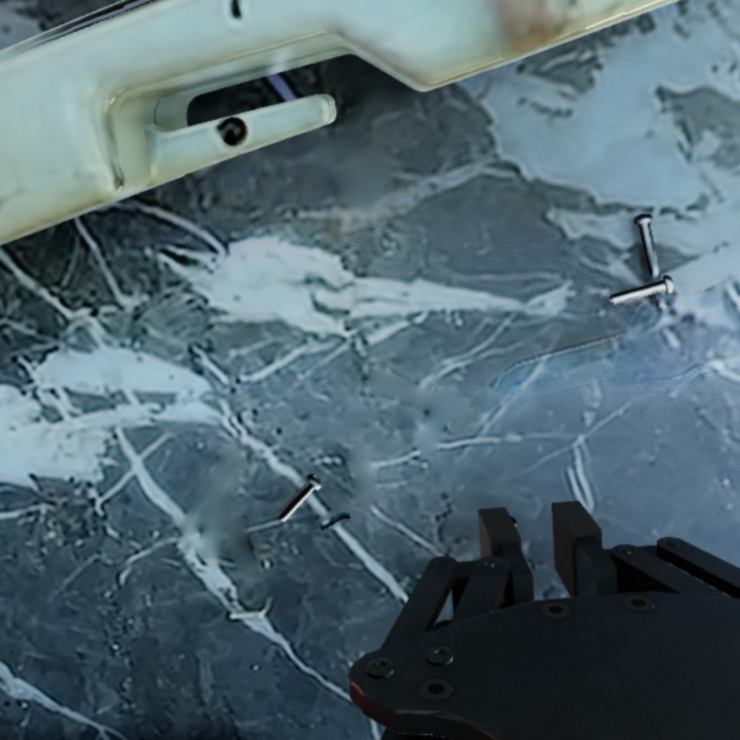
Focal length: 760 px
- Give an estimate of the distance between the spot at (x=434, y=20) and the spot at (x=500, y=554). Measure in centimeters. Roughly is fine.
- about 11cm
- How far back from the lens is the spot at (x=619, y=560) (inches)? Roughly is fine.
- about 7in
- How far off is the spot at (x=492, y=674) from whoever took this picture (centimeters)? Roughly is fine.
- about 13cm
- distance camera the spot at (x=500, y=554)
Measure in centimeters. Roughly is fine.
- about 18cm
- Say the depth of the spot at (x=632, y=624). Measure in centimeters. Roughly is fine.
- about 14cm
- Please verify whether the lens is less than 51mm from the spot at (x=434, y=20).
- no
